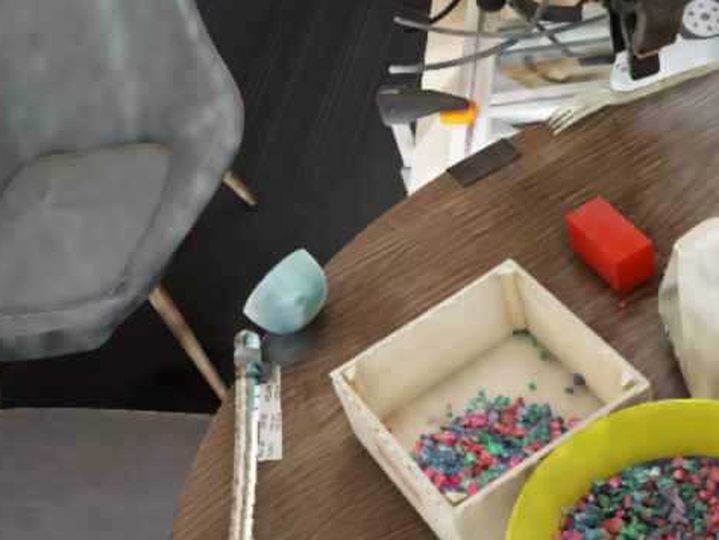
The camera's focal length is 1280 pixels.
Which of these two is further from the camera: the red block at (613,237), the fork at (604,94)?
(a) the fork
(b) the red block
a

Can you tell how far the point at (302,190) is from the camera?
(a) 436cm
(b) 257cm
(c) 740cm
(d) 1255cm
b

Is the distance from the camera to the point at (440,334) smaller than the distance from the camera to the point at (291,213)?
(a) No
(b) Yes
b

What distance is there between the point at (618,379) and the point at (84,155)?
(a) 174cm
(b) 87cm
a

